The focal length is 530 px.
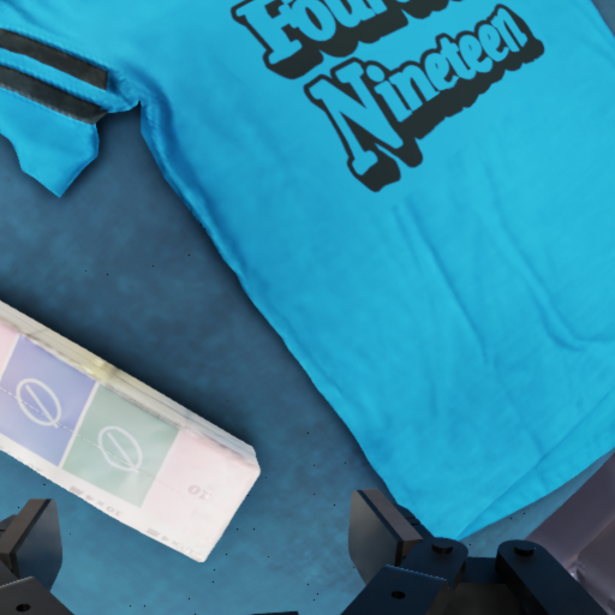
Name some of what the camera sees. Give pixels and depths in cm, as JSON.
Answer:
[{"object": "blue shirt", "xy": [469, 157], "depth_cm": 38.0}]

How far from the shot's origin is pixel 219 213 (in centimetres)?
33.9

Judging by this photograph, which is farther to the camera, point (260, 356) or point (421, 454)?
point (421, 454)

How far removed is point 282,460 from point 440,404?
0.123 m

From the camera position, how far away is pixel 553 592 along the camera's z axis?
8.4cm

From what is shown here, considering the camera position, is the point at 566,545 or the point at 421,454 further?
the point at 566,545

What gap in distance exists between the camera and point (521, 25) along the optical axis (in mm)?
394

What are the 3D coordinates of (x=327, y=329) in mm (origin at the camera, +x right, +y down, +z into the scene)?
(13, 15, 358)

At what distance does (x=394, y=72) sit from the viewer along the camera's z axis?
1.206ft

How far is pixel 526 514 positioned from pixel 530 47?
1.282ft

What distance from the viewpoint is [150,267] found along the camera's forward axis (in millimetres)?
335

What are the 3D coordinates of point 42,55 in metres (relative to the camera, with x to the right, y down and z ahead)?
(-0.168, -0.180, 0.303)

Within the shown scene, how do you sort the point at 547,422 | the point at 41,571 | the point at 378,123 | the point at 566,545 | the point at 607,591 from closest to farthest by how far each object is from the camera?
the point at 41,571 < the point at 378,123 < the point at 547,422 < the point at 607,591 < the point at 566,545

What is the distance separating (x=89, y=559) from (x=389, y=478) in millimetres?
228

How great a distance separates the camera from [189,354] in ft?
1.120

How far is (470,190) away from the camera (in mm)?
381

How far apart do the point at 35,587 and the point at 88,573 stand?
0.316 meters

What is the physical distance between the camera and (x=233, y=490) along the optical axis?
0.299 m
